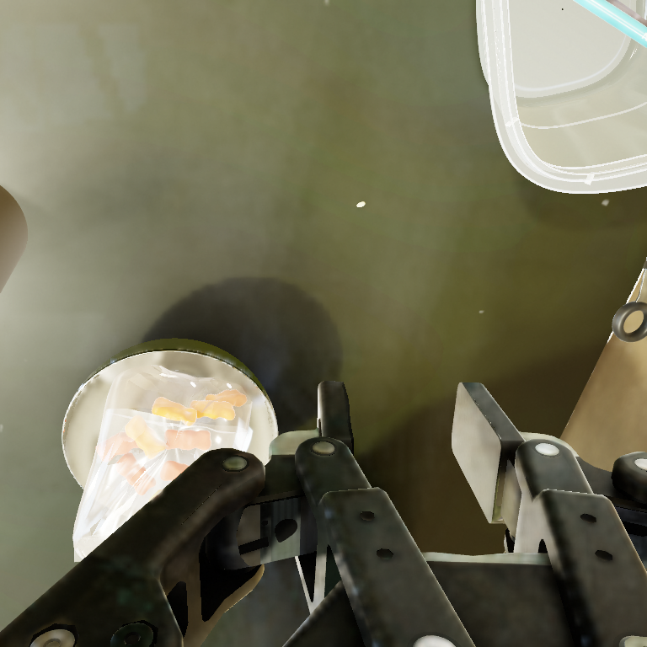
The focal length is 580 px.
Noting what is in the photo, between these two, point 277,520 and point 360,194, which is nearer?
point 277,520

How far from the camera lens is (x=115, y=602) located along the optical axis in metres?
0.079

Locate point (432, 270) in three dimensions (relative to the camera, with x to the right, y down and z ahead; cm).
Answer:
(7.2, -3.5, 38.3)

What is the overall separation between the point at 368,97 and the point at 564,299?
196mm

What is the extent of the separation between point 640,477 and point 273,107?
275mm

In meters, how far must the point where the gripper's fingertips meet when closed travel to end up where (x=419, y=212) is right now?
0.220

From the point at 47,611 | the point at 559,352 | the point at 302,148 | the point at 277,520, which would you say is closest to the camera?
the point at 47,611

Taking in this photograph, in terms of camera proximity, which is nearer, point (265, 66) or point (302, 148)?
point (265, 66)

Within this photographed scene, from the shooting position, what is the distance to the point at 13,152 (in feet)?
1.037

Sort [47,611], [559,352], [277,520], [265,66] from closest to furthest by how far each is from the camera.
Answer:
[47,611] < [277,520] < [265,66] < [559,352]

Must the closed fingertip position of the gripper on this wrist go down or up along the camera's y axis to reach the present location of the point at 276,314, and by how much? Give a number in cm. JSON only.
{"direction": "up", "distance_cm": 3.2}

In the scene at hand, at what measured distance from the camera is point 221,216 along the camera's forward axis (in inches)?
13.69

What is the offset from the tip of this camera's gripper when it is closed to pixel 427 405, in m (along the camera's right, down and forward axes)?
(0.055, 0.034, 0.258)

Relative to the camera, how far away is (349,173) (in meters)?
0.348

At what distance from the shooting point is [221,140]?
330mm

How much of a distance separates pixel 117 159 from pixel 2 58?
0.234 ft

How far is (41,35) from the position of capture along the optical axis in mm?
296

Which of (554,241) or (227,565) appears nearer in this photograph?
(227,565)

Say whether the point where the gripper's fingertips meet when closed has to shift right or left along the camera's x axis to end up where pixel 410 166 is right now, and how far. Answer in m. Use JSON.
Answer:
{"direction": "right", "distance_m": 0.031}

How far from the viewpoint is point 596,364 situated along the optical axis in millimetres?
436

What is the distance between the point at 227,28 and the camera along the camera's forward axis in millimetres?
306

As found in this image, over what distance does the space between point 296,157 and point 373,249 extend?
0.248 ft

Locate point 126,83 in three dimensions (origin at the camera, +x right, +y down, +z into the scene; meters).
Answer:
(-0.105, -0.127, 0.310)

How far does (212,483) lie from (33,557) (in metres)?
0.405

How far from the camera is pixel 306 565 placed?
0.394ft

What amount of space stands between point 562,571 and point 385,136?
295 mm

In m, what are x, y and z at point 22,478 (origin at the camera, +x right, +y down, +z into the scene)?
(-0.208, 0.107, 0.403)
